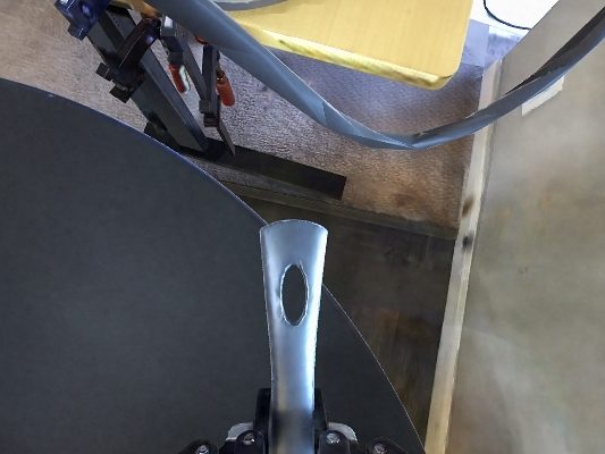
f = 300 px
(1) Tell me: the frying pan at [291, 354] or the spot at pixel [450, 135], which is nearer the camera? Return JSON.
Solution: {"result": "spot at pixel [450, 135]"}
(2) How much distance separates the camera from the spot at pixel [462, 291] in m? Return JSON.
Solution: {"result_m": 0.928}
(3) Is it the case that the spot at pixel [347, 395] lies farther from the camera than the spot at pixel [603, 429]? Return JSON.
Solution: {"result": false}
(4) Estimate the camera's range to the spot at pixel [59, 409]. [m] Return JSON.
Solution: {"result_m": 0.219}
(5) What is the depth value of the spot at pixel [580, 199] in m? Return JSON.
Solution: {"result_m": 0.622}
